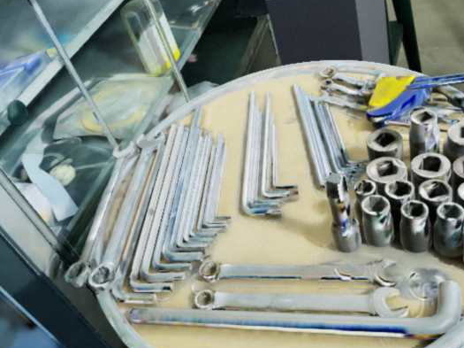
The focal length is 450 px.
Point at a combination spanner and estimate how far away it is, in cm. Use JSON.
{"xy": [358, 274], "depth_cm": 34.1}
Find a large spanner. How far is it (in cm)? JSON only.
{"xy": [115, 237], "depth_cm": 45.0}
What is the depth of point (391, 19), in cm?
163.5
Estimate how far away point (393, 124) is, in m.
0.427
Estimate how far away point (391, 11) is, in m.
1.674
